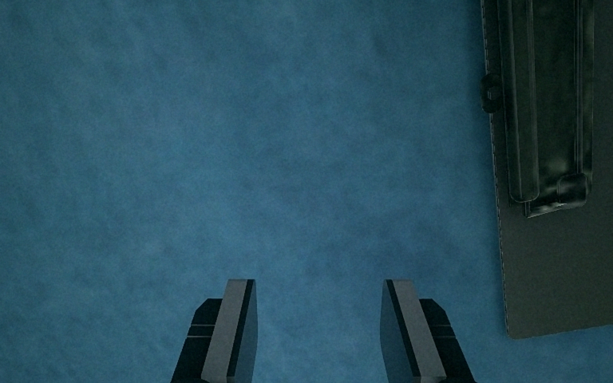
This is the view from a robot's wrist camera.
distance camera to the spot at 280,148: 19 centimeters
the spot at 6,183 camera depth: 20 centimeters
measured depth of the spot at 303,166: 20 centimeters
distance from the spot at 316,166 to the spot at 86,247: 10 centimeters
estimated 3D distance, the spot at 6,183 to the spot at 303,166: 12 centimeters
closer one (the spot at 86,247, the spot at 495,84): The spot at 495,84
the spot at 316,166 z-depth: 20 centimeters
